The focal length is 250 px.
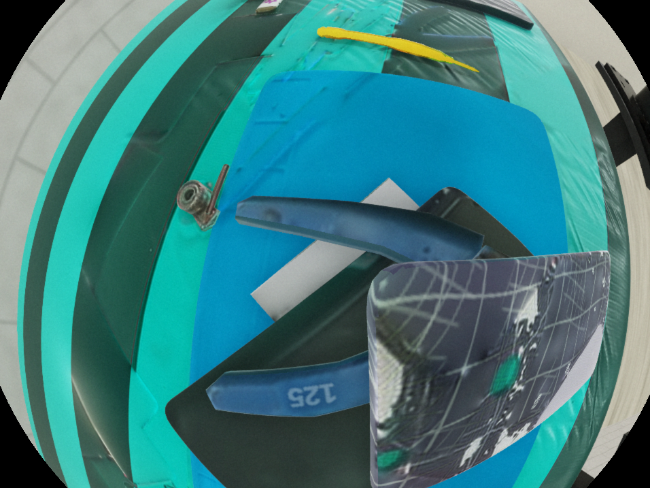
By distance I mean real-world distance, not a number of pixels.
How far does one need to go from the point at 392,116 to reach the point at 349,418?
136 millimetres

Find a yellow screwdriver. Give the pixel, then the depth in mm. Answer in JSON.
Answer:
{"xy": [427, 50], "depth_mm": 120}

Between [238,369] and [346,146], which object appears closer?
[238,369]

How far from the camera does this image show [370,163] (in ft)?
0.363

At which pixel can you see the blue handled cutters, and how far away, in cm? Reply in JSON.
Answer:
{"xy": [406, 243], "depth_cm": 7.3}

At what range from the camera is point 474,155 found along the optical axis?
106mm

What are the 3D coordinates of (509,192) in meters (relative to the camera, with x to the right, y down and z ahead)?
(0.095, -0.026, 0.100)

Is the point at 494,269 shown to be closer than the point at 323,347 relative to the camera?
Yes

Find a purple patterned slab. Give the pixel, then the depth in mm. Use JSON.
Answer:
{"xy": [453, 378], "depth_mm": 47}

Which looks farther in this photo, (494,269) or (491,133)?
(491,133)

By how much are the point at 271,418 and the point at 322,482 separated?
3.0 centimetres

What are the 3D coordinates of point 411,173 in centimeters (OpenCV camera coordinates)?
(4.0, -3.3, 10.7)

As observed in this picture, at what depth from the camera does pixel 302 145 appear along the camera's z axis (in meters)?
0.116

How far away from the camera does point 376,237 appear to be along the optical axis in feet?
0.245

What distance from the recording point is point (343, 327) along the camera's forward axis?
0.247 ft

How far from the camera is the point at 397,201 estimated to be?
96 mm

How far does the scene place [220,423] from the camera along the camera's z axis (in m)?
0.063

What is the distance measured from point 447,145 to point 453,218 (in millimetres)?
48

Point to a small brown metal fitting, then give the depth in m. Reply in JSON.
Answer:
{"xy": [200, 196], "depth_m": 0.104}

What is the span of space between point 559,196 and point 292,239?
0.154 metres

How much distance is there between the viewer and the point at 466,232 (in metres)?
0.073
